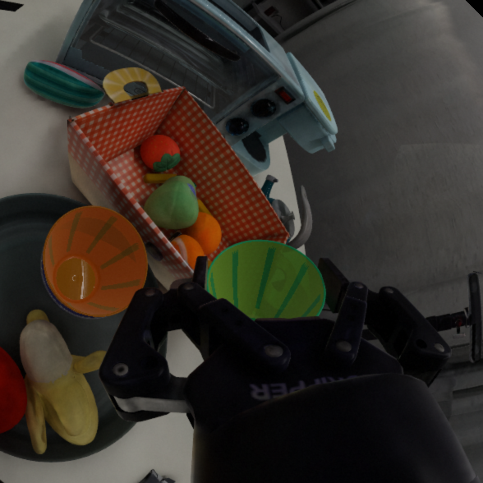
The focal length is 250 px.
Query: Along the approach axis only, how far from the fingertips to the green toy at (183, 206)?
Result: 114 millimeters
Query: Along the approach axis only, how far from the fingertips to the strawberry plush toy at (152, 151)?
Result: 162 millimeters
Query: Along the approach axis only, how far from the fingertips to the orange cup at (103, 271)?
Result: 37 millimeters
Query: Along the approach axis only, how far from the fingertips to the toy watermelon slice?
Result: 116 millimeters
